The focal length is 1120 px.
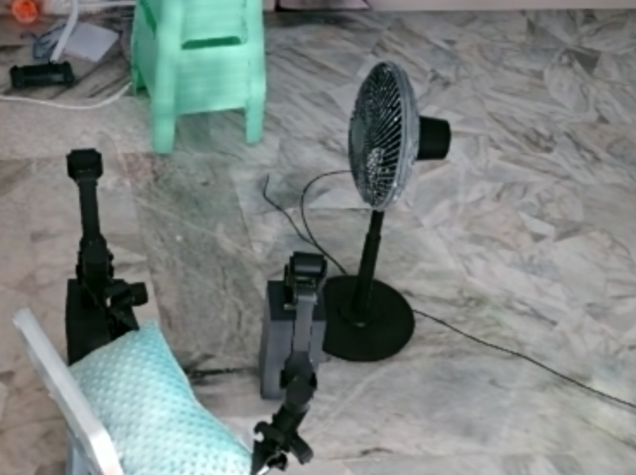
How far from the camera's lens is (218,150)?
12.214ft

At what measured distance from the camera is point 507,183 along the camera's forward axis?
12.357 feet

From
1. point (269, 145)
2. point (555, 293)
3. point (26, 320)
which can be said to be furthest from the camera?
point (269, 145)

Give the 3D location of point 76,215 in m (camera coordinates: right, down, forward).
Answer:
(-0.735, -0.065, 3.421)

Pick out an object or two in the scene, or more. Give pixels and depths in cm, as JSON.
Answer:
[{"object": "chair", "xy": [69, 400], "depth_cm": 210.5}, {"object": "fan", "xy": [373, 303], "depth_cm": 322.4}, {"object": "green plastic stool", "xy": [173, 26], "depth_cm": 339.5}, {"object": "turquoise pillow", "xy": [164, 419], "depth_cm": 229.1}]

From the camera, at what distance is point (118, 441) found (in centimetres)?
229.4

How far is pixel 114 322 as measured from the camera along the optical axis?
8.283 feet

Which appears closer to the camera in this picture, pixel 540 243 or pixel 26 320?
pixel 26 320

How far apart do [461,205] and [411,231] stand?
22.4 centimetres

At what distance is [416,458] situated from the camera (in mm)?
2894

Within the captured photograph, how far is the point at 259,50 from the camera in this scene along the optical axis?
354.9cm

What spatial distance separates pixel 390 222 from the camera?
355.7 cm

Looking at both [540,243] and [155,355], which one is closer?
[155,355]

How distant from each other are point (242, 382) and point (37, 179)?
1018 millimetres

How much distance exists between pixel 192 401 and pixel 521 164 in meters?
1.892

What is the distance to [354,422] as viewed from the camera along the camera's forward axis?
2959mm

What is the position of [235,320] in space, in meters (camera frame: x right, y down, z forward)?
(-0.236, 0.238, 3.178)

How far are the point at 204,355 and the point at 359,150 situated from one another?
0.770 meters
